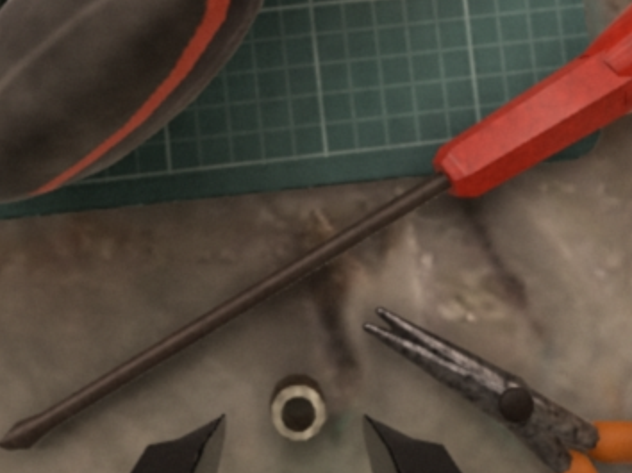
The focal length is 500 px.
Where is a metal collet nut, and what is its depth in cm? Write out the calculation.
Position in the image: (316, 422)
Endpoints: (298, 373), (298, 438)
Apparent size = 438 - 373 = 65 px
Actual size ≈ 1.9 cm
Distance = focal length × actual size / apparent size = 500 × 1.9 / 65 = 14.6 cm
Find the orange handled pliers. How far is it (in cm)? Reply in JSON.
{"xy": [531, 418], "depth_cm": 15.3}
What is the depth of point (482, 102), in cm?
17.0
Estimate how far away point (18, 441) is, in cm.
15.6
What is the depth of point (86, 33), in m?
0.083
